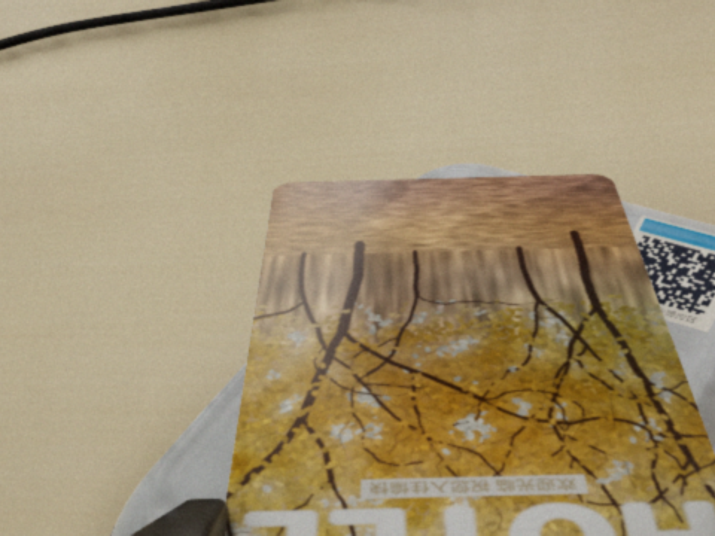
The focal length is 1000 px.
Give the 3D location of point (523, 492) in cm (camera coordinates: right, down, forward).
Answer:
(1.8, 2.4, 10.7)

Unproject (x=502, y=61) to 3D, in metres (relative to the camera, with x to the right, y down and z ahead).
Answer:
(0.046, -0.066, 0.318)

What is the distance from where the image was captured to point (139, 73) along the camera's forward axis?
35.7 cm

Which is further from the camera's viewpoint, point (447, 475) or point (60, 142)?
point (60, 142)

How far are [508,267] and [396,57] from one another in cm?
20.4

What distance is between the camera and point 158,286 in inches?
10.39

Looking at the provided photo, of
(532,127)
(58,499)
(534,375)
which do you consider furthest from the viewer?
(532,127)

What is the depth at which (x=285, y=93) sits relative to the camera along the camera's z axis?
328mm

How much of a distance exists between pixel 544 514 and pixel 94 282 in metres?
0.19

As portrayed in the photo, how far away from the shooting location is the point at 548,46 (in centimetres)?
31.9

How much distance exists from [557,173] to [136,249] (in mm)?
117

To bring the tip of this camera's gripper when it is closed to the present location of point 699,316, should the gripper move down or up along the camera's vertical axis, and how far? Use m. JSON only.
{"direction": "up", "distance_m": 0.021}

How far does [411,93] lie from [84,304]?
0.394ft

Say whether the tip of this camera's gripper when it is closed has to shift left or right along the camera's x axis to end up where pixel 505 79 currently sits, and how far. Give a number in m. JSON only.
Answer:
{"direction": "right", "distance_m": 0.034}

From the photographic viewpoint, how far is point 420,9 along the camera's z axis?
35.5 cm

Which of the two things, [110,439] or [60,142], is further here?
[60,142]

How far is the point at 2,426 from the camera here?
236mm

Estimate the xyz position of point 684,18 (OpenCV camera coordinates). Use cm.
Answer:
(10.4, -8.0, 31.7)

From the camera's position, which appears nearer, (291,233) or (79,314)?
(291,233)

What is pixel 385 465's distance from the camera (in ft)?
0.36

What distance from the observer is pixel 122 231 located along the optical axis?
0.938ft

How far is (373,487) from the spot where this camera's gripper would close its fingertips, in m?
0.01

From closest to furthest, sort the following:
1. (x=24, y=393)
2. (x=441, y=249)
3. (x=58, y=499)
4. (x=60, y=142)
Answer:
(x=441, y=249), (x=58, y=499), (x=24, y=393), (x=60, y=142)

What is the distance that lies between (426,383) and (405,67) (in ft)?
0.72

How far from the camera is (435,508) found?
4.17 inches

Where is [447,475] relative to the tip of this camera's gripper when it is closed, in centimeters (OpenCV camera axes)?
(-0.2, -0.7, 0.1)
